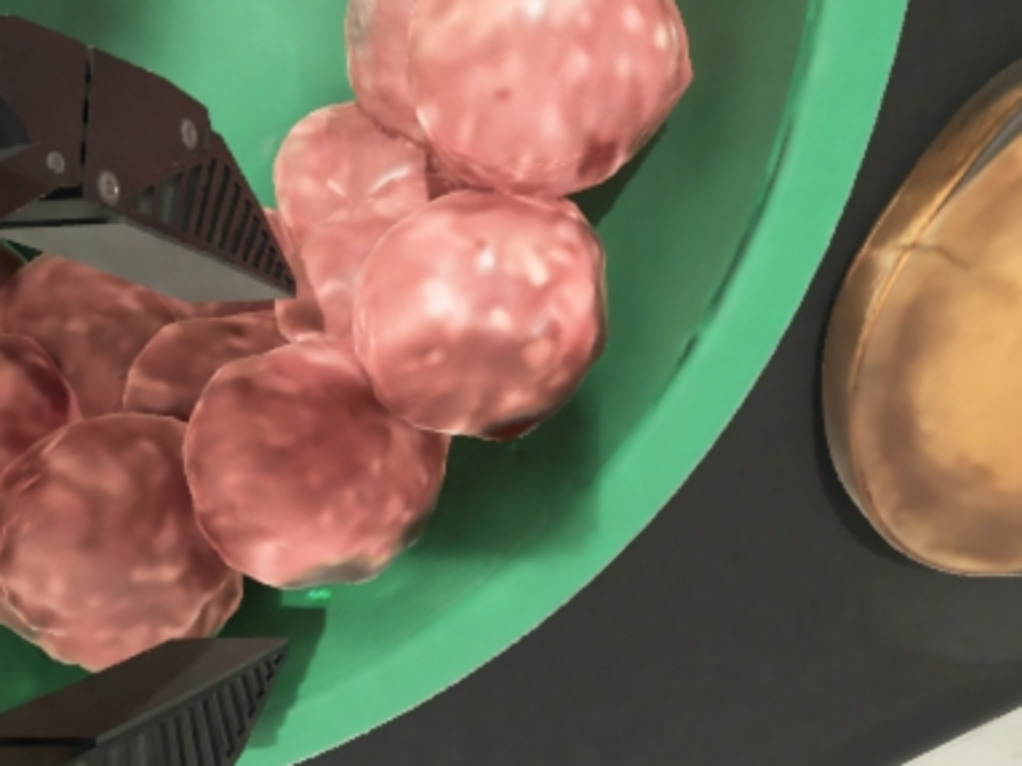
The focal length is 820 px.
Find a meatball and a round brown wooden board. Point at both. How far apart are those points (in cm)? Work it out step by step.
Meatball: at (332, 449), depth ≈ 20.6 cm
Round brown wooden board: at (983, 412), depth ≈ 36.0 cm
Difference across the image ≈ 23.9 cm
Depth difference = 36.0 − 20.6 = 15.4 cm
Distance = √(difference across the image² + depth difference²) = √(23.9² + 15.4²) = 28.4 cm
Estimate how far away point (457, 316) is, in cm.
19.5
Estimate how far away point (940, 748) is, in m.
0.505
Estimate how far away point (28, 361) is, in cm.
25.5
